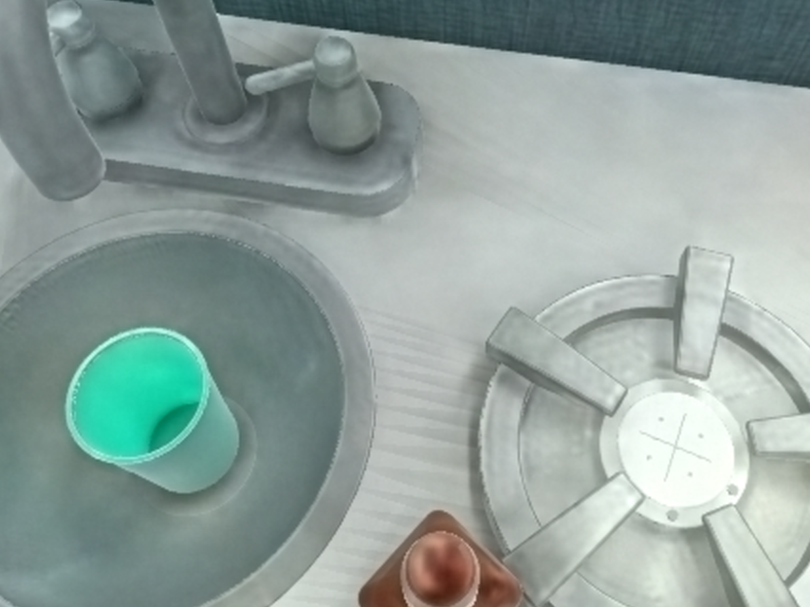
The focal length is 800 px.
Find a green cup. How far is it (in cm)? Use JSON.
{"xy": [147, 374], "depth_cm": 30.8}
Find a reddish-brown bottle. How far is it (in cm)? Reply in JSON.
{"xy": [448, 588], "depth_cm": 15.8}
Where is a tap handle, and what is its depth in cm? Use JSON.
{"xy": [336, 73], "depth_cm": 27.9}
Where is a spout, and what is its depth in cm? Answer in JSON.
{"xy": [12, 99], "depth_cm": 18.1}
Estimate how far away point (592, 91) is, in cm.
34.7
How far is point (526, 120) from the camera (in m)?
0.340
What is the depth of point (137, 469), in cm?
27.5
